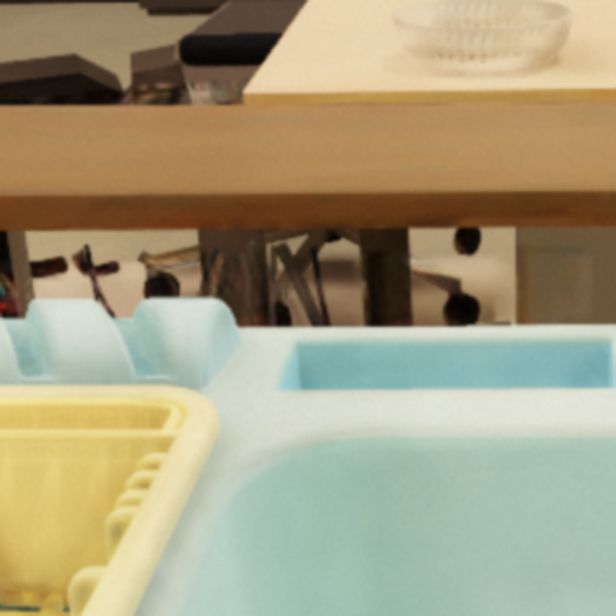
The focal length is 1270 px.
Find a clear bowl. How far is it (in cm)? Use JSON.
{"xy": [523, 31], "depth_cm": 115.6}
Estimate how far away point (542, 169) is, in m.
0.48
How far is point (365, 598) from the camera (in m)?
0.33
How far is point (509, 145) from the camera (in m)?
0.52
